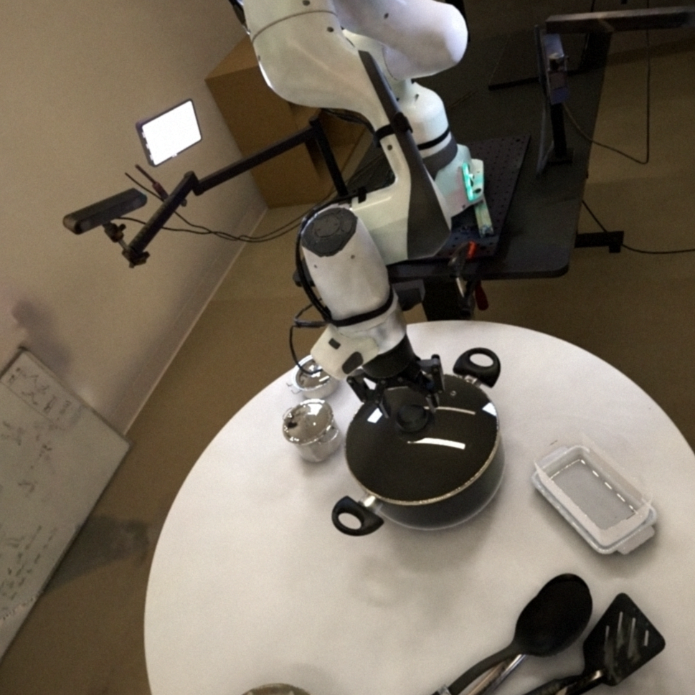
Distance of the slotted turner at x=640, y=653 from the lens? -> 68.1cm
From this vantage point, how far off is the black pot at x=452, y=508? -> 85.8cm
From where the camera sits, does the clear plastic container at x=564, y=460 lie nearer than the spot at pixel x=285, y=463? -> yep
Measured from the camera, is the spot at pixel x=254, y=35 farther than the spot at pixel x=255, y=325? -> nope
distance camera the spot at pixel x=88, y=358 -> 232.2cm
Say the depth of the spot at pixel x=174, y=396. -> 253.4cm
